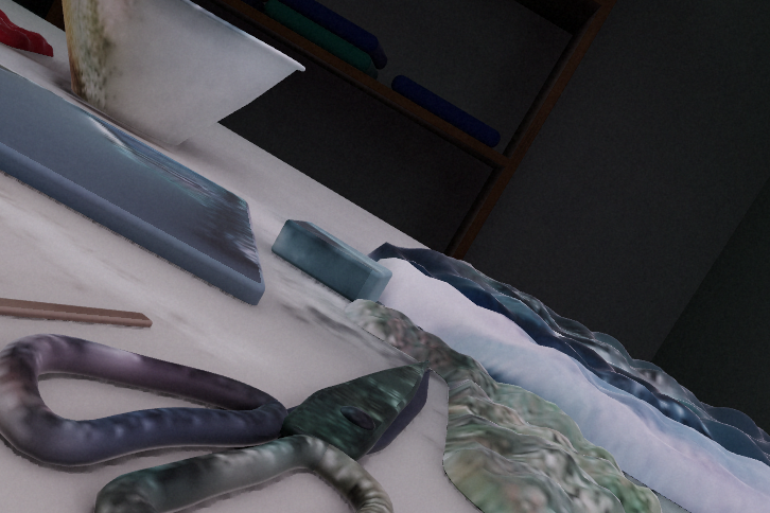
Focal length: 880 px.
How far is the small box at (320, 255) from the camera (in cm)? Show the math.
True size ≈ 6.8 cm
Edge pixels: (280, 231), (381, 292)
Size in pixels = sqrt((381 - 280)^2 + (292 - 231)^2) = 118 px
Depth = focal length * true size / size in pixels = 880 * 6.8 / 118 = 50.7 cm
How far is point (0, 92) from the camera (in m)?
0.45
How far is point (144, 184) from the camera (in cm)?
42.7
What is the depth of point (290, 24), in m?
2.06
